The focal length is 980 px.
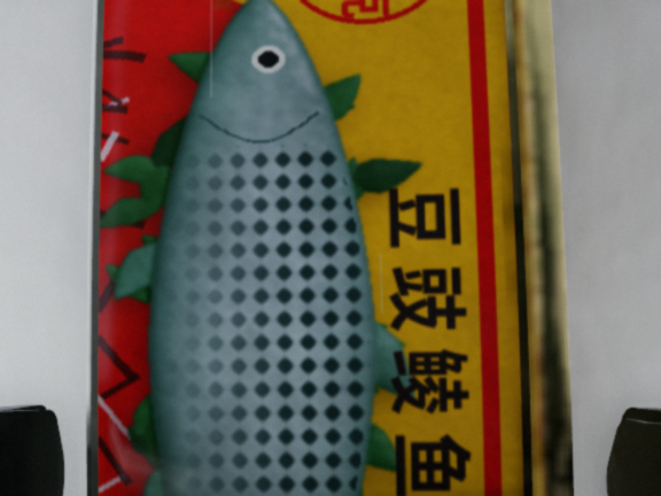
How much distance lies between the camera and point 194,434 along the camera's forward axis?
86 mm

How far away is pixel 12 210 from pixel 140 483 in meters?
0.084

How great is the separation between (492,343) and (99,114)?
0.042m

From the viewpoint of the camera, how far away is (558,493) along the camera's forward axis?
0.084 meters

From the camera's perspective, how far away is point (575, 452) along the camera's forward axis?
15.7 centimetres

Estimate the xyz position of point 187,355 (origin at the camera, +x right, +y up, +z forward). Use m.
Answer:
(-0.013, -0.010, 0.087)

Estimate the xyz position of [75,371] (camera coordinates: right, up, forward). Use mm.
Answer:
(-40, -19, 155)

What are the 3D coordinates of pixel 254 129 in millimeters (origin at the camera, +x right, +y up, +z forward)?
(-7, 11, 90)

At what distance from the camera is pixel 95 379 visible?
0.290 feet

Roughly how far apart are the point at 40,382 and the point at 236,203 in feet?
0.260

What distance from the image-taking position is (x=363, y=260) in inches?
3.45

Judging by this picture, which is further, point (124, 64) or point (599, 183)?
point (599, 183)

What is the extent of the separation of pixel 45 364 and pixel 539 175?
9.6cm

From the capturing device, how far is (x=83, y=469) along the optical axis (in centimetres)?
15.3

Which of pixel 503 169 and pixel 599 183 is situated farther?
pixel 599 183

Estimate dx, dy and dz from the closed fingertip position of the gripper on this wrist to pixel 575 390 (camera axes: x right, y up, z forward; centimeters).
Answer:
(3.8, -0.4, 3.7)

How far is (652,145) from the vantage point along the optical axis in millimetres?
165

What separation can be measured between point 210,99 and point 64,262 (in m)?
0.076

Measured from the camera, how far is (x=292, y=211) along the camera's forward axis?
3.48 inches

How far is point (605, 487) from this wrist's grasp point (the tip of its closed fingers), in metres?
0.058

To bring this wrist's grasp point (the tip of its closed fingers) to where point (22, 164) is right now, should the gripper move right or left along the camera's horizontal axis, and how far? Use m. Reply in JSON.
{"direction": "left", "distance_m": 0.052}

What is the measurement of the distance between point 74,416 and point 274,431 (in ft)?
0.251

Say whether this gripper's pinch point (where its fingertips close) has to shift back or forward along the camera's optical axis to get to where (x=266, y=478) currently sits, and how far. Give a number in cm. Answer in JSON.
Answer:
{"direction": "back", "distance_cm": 3.5}

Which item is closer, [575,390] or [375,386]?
[375,386]

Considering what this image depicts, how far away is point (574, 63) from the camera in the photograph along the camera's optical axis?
16.7cm
